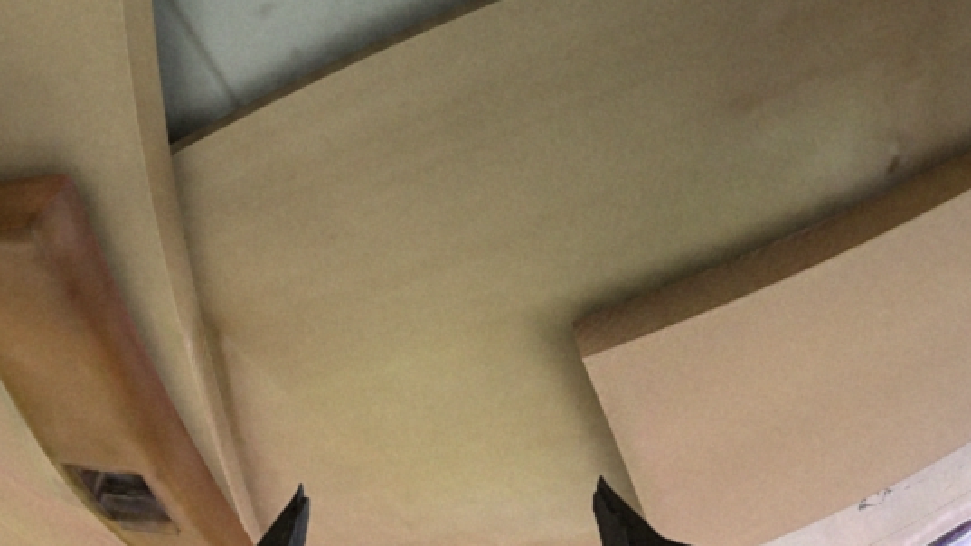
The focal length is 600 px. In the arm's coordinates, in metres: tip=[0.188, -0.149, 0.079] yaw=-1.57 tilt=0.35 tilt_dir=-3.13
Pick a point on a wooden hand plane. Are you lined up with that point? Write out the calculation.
Wooden hand plane: pixel (55, 344)
Spot straight below the gripper: (440, 271)
Gap right in the picture ≈ -0.117 m
Gap up in the picture ≈ 0.004 m
Picture right, in the arm's axes = (cos(yaw), sin(yaw)) = (cos(-1.57), sin(-1.57)) = (0.001, -1.000)
Picture up, in the arm's axes = (-sin(yaw), cos(yaw)) = (1.000, 0.001)
Move = gap right × picture right + gap up × picture up = -0.117 × (0.001, -1.000) + 0.004 × (1.000, 0.001) = (0.004, 0.117) m
New position = tip + move = (0.188, -0.149) + (0.004, 0.117) = (0.192, -0.032) m
Length of the move = √(0.004² + 0.117²) = 0.117 m
Lined up (within 0.02 m)? 0.117 ≥ 0.02, so no
